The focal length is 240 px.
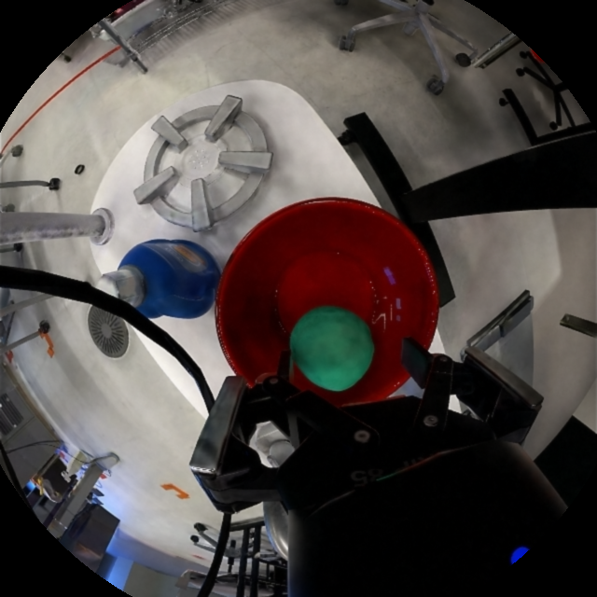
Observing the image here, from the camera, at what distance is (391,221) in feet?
0.45

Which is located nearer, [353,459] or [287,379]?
[353,459]

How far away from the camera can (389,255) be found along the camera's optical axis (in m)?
0.17

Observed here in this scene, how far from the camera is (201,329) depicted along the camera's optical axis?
229mm

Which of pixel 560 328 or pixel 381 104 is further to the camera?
pixel 560 328

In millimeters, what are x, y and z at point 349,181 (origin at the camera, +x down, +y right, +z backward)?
(-112, 49, -203)

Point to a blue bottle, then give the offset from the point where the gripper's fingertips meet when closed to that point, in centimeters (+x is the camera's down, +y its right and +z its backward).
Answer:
[172, 266], offset (-5.8, -11.4, 3.6)

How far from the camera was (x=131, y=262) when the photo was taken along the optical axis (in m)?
0.11

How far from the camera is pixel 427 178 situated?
60.2cm

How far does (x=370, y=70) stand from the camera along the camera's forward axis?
0.51 meters

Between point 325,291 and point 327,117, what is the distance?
0.65 meters

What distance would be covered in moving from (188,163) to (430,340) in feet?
0.85

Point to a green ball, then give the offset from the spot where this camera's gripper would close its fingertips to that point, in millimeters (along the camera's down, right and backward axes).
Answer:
(326,335), offset (-14, -17, 19)

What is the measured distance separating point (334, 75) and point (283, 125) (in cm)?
66.4

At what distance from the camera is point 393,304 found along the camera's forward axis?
0.19 m

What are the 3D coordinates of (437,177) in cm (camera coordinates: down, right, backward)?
(-39.2, 44.9, -60.2)

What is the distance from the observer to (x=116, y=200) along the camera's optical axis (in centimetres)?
19.3

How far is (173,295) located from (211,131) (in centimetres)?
15.1

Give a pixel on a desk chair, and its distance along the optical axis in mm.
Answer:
(436, 89), 481 mm

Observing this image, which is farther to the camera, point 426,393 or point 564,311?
point 564,311
